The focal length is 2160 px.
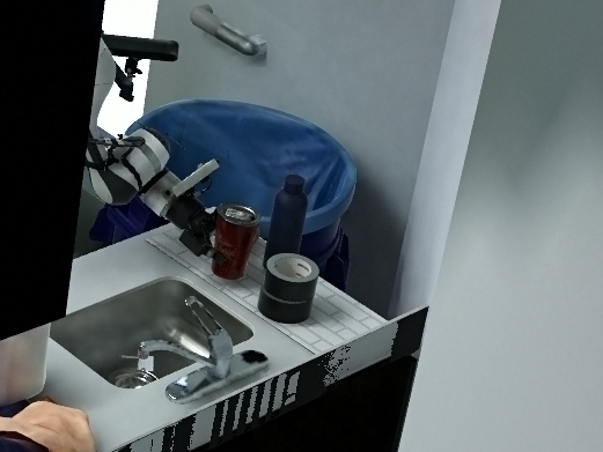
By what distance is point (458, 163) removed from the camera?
14.174ft

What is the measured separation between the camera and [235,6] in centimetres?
545.9

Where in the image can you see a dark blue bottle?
(291,232)

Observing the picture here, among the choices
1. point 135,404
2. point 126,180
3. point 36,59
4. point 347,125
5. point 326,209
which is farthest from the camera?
point 347,125

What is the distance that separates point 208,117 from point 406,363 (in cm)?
108.9

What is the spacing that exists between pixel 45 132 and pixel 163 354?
52.27 inches

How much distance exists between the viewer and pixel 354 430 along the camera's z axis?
462.2 cm

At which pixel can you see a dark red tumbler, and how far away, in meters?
[235,239], 4.435 meters

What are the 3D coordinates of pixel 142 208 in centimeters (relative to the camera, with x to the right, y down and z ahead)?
(-36.5, -4.0, 495.8)

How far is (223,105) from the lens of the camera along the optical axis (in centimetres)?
527.6

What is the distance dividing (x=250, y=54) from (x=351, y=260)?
57.5 cm

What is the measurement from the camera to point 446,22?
4976mm

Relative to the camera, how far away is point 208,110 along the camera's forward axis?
5269 mm

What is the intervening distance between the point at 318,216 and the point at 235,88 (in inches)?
29.48

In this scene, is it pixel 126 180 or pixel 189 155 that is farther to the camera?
pixel 189 155

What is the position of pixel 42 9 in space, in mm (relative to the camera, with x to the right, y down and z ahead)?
(-379, -317, 3152)

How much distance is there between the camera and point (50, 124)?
10.778ft

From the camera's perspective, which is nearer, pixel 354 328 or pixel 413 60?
pixel 354 328

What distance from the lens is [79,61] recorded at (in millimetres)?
3265
